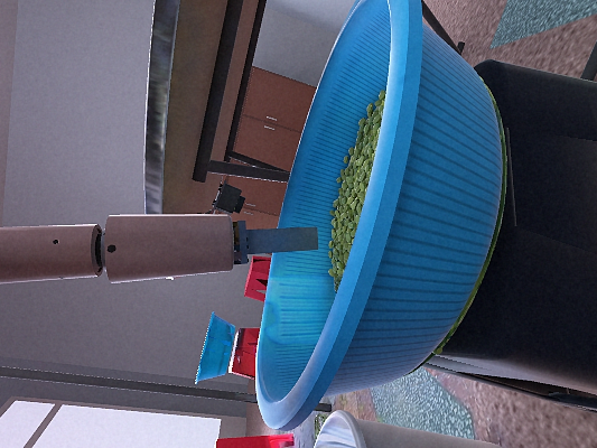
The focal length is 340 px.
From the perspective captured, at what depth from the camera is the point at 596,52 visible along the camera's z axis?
2.120 ft

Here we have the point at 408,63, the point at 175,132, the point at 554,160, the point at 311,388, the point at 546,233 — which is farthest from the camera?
the point at 175,132

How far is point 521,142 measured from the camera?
0.276 metres

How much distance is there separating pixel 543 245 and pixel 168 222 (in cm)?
27.9

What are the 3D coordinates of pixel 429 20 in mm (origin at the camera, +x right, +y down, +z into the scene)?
(392, -605, 983)

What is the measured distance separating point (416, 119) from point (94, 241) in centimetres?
26.8

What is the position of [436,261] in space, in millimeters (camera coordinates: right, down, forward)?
(84, 23, 200)

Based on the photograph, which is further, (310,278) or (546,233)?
(310,278)

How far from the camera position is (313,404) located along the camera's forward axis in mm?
202

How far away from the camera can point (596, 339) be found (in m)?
0.226

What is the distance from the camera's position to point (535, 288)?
0.760ft

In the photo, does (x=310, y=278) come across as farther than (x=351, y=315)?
Yes

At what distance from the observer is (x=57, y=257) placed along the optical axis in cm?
26.9

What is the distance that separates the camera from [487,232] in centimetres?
21.6

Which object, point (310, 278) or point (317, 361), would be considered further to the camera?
point (310, 278)

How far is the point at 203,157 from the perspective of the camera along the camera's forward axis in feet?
2.046

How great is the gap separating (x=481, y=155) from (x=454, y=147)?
1.05 inches

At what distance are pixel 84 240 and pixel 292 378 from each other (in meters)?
0.237

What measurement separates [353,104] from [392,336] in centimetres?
36.1

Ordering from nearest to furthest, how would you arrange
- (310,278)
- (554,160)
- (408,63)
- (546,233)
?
(408,63)
(546,233)
(554,160)
(310,278)

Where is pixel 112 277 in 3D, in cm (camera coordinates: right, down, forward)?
(-12.4, 3.6, 23.7)

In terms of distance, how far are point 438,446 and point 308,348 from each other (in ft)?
1.334

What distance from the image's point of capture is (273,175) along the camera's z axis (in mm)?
758
